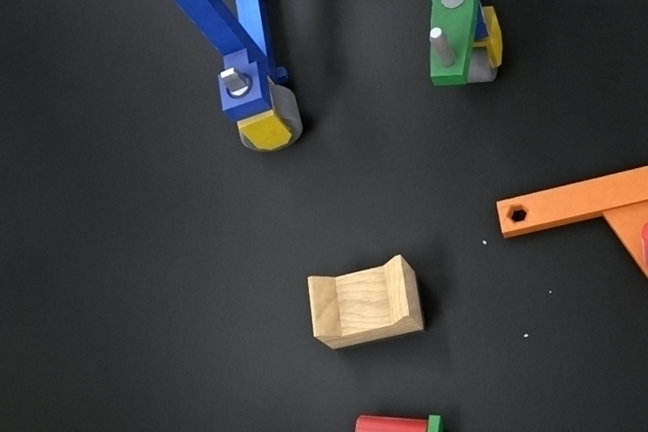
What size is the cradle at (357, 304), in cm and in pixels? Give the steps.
Physical span ≈ 6.4 cm
Endpoints: (312, 315), (419, 291)
Apparent span = √((419 − 312)² + (315 − 291)²) = 110 px
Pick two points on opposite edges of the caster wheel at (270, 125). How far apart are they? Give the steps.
Physical span ≈ 4.5 cm
Endpoints: (254, 150), (292, 92)
Apparent span = √((292 − 254)² + (150 − 92)²) = 69 px
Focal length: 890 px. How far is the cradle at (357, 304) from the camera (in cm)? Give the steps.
Depth = focal length × physical span ÷ apparent span = 890 × 6.4 ÷ 110 = 51.8 cm
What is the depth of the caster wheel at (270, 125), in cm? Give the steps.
Depth = focal length × physical span ÷ apparent span = 890 × 4.5 ÷ 69 = 58.0 cm
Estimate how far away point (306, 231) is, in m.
0.561
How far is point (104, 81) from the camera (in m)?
0.651
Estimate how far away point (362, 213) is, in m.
0.553
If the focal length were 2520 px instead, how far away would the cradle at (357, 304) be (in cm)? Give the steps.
Depth = focal length × physical span ÷ apparent span = 2520 × 6.4 ÷ 110 = 146.6 cm
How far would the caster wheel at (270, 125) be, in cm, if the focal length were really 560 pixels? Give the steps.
Depth = focal length × physical span ÷ apparent span = 560 × 4.5 ÷ 69 = 36.5 cm
